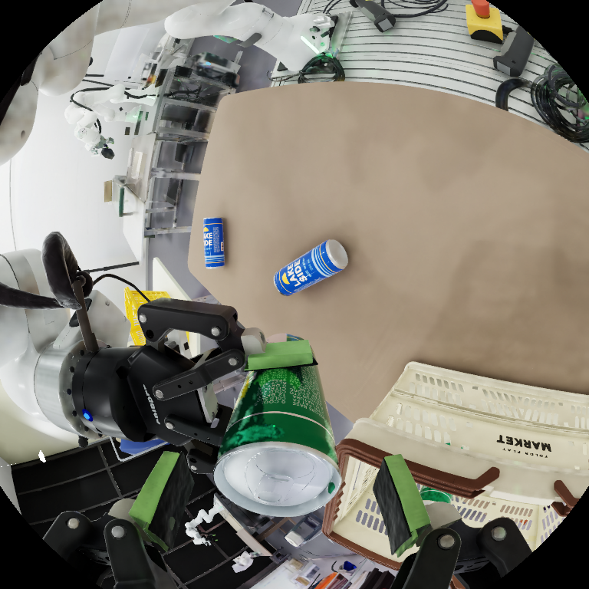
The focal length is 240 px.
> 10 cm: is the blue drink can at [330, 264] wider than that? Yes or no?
no
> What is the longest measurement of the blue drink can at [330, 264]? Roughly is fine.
14 cm
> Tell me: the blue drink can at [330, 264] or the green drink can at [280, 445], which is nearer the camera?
the green drink can
